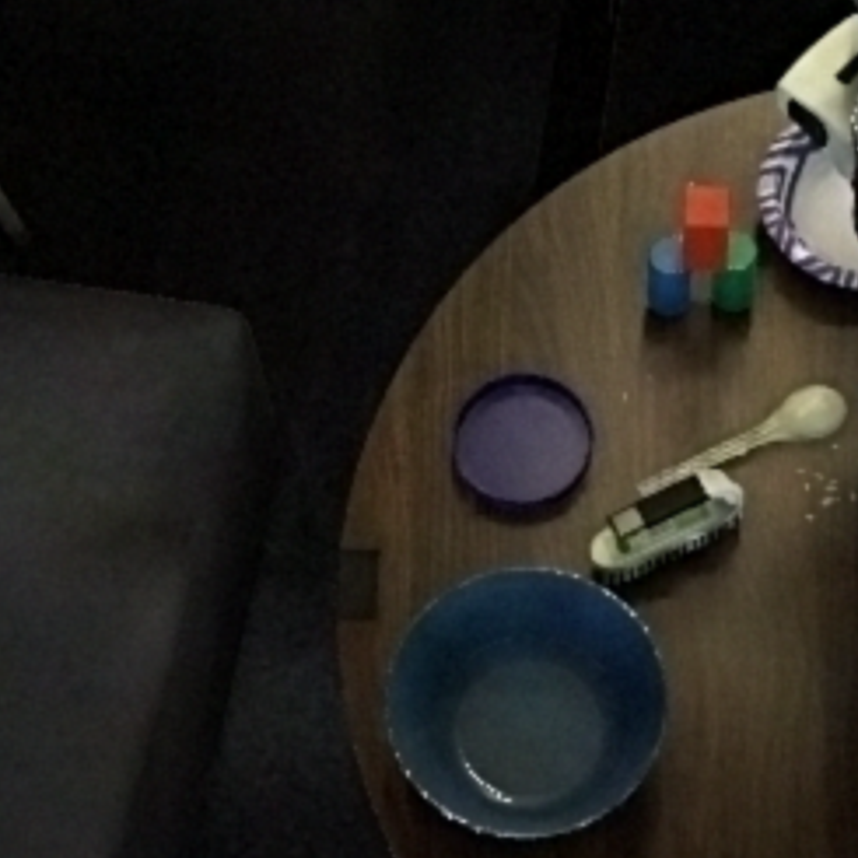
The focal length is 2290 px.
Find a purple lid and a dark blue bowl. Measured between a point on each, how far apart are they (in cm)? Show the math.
Purple lid: at (520, 467), depth ≈ 152.5 cm
Dark blue bowl: at (527, 712), depth ≈ 146.6 cm
Offset in the image plane ≈ 16.0 cm
Depth offset = 152.5 - 146.6 = 5.9 cm
Distance = √(offset in the image plane² + depth offset²) = √(16.0² + 5.9²) = 17.1 cm
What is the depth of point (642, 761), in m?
1.399
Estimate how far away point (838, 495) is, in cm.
150.8
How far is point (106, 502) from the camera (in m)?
2.302
